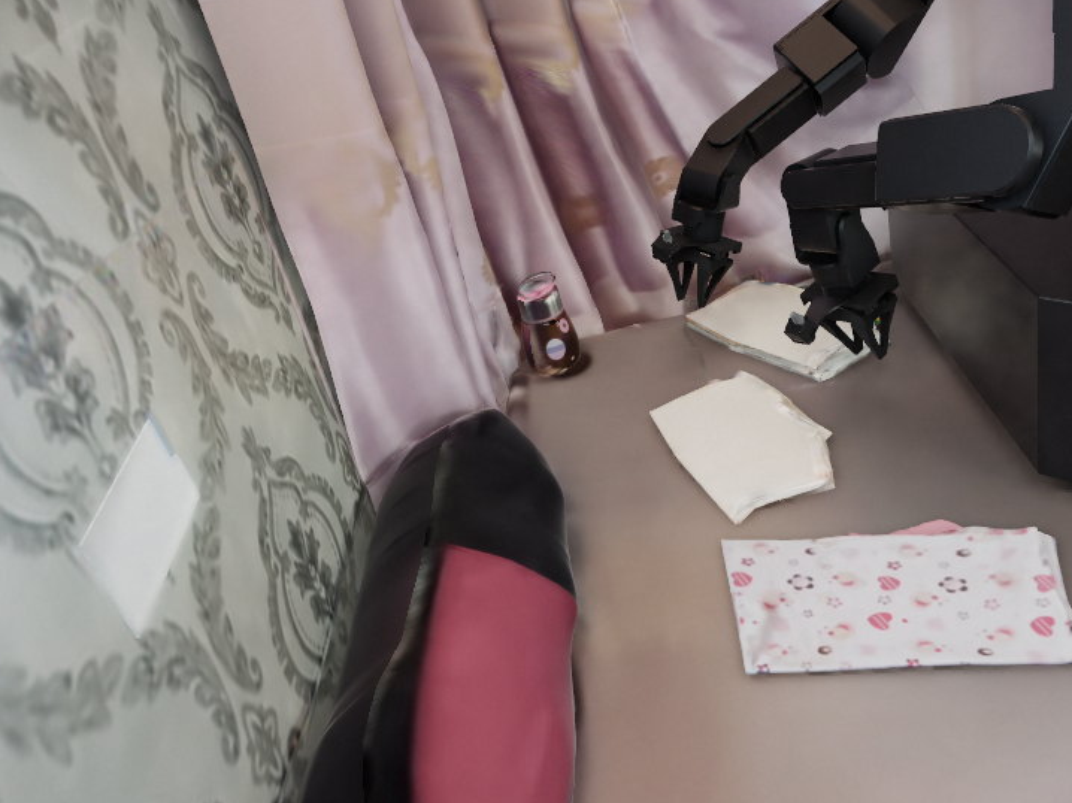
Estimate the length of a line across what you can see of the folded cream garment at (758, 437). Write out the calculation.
Real size ~ 16.8 cm
Opposite edges: (688, 471), (806, 415)
Size in pixels = sqrt((806 - 688)**2 + (471 - 415)**2) = 131 px
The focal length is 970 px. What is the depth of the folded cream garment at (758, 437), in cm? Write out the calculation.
Depth = focal length * real size / size in pixels = 970 * 16.8 / 131 = 124.4 cm
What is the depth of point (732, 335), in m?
1.41
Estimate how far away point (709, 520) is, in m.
1.09
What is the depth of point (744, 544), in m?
1.04
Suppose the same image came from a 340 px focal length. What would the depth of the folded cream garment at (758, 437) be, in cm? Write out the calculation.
Depth = focal length * real size / size in pixels = 340 * 16.8 / 131 = 43.6 cm
